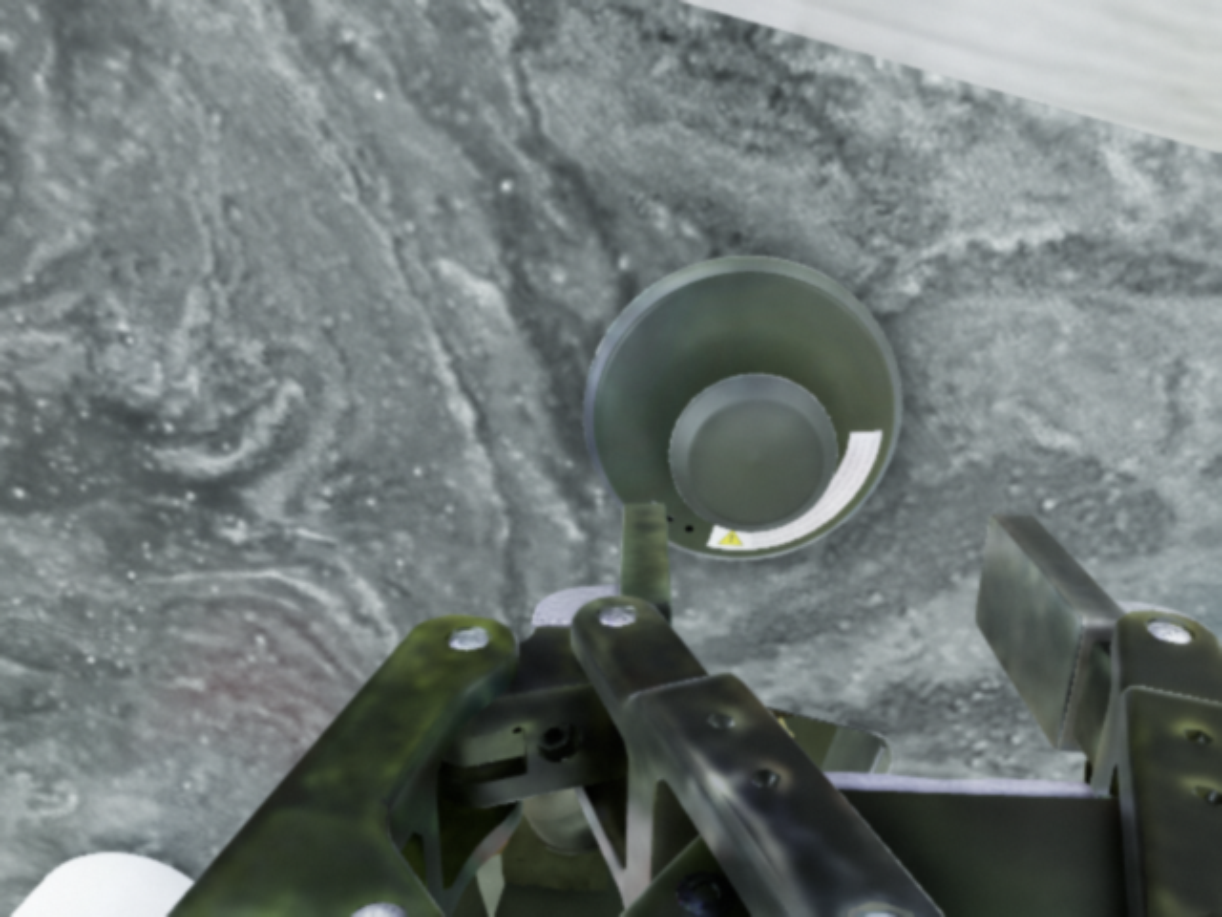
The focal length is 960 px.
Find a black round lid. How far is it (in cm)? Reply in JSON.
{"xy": [764, 457], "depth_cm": 21.5}
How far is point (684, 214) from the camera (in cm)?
24.1
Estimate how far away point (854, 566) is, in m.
0.273
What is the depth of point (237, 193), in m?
0.244
